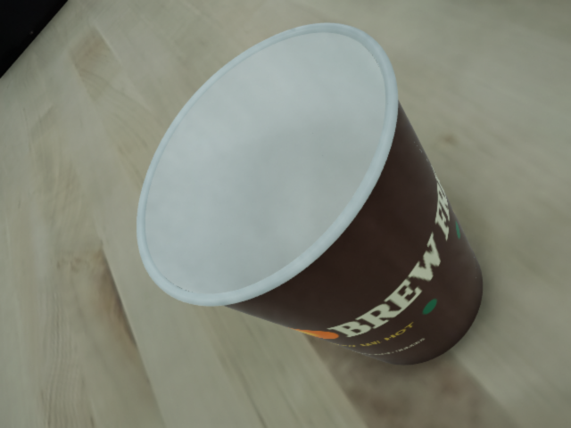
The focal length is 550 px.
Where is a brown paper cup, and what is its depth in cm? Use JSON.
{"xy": [289, 135], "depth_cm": 20.3}
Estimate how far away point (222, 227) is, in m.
0.20
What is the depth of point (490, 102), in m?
0.25
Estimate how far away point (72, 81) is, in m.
0.57
